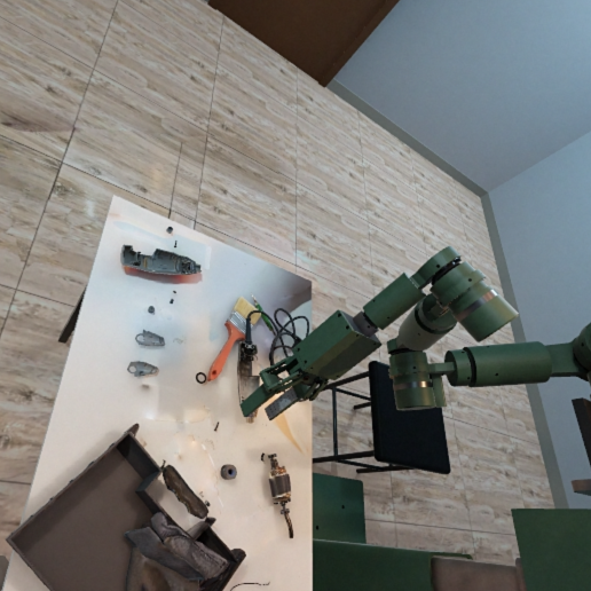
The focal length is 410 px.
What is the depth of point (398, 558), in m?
0.828
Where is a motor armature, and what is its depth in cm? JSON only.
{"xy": [278, 479], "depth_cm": 75.0}
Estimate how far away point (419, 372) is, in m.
0.750
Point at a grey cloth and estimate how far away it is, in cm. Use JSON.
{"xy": [202, 559], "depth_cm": 60.6}
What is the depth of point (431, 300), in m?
0.594
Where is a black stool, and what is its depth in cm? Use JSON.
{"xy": [401, 443], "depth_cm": 145.3}
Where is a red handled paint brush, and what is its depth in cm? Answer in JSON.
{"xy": [234, 331], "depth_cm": 84.1}
